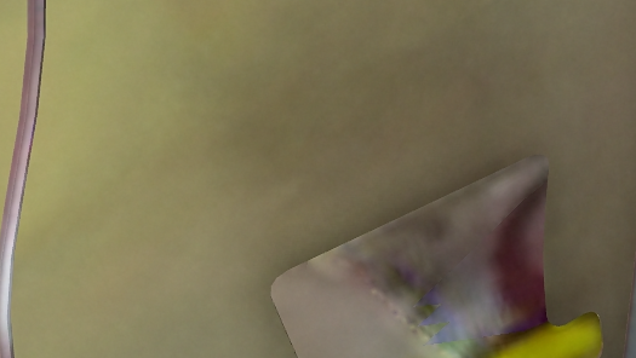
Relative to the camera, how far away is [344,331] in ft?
1.386

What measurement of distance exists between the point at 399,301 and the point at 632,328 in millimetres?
60

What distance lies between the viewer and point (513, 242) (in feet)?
1.427

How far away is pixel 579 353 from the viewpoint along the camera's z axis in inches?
16.76

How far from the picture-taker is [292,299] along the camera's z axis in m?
0.424

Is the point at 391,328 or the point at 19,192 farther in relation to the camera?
the point at 391,328

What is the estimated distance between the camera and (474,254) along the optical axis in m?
0.433

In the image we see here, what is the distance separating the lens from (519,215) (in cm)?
43.6

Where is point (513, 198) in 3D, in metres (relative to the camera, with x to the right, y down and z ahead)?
(0.029, 0.003, 0.437)

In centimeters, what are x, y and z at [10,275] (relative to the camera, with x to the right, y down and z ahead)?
(-1.8, 0.6, 16.9)

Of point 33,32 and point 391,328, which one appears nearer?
point 33,32

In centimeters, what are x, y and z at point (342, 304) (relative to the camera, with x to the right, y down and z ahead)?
(0.3, 1.8, 42.5)

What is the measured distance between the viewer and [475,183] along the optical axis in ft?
1.434

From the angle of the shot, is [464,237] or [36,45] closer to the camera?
[36,45]

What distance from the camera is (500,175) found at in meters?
0.438

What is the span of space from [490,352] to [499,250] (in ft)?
0.050

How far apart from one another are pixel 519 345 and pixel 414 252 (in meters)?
0.021

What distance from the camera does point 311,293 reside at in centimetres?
42.5

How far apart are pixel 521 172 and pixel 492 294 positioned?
0.063 feet
